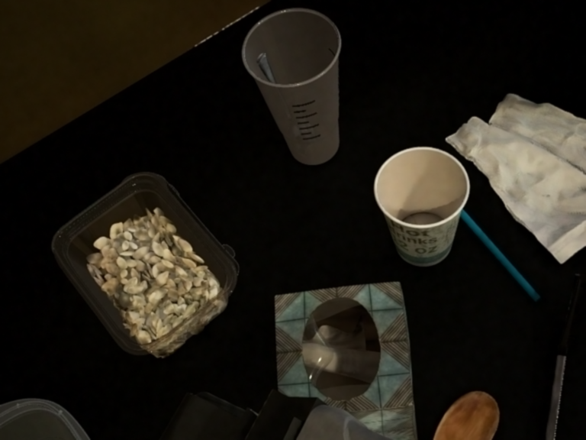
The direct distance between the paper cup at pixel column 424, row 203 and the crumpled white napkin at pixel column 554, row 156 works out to 150 mm.
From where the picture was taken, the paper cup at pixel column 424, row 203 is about 878 mm away.
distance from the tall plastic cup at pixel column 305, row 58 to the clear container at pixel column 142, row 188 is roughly 225 mm
